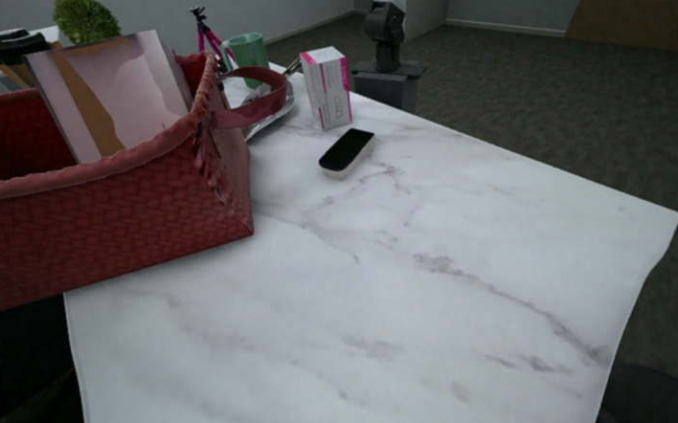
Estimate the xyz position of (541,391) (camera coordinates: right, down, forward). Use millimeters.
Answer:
(169, 150, 208)

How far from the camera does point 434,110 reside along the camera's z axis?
6.301 ft

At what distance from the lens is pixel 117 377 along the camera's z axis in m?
0.262

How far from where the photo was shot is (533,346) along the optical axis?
23.0 cm

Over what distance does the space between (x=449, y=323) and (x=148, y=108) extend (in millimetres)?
454

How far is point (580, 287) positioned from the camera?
0.258 m

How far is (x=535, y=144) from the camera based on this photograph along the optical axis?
1.517 metres

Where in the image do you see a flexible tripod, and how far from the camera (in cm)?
(201, 32), 80.8 cm

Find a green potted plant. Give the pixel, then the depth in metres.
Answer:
(79,25), 0.588 metres

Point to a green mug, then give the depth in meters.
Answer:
[245, 47], 0.638 meters

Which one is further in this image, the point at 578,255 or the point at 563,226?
the point at 563,226

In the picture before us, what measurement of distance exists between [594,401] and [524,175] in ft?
0.917

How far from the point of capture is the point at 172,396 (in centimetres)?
24.4

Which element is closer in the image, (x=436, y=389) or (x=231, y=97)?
(x=436, y=389)

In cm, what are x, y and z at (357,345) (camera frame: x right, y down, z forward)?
(1.9, 13.1, 25.1)

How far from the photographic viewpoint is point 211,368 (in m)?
0.256

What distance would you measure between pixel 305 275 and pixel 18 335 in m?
0.818

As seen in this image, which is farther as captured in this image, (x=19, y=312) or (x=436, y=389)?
(x=19, y=312)

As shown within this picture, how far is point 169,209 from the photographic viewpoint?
0.284 metres

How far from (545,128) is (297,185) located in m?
1.884
